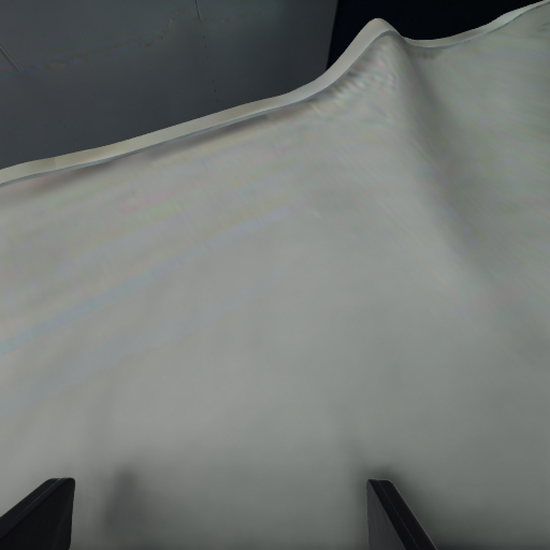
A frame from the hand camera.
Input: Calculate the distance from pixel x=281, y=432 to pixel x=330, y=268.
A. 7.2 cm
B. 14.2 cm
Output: A
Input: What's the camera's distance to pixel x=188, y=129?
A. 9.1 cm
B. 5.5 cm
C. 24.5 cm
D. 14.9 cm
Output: D
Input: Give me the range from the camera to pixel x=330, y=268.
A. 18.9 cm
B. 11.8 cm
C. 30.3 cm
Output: B
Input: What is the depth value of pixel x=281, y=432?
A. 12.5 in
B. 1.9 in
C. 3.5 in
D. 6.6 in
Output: C
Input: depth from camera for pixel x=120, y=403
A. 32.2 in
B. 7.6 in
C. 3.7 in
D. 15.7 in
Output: C
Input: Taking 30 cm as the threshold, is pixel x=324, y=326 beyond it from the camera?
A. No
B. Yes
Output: A
